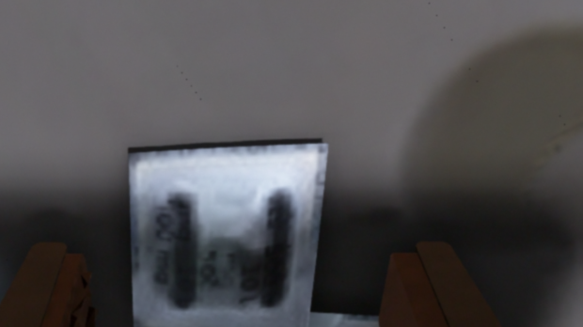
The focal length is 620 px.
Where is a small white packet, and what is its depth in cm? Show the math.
Pixel: (224, 244)
Edge pixels: (130, 243), (318, 238)
Apparent size = √((318 - 130)² + (243 - 238)²) = 188 px
True size ≈ 2.6 cm
Depth = focal length × true size / apparent size = 620 × 2.6 / 188 = 8.6 cm
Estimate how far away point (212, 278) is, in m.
0.09
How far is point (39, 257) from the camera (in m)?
0.07
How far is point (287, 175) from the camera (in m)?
0.08
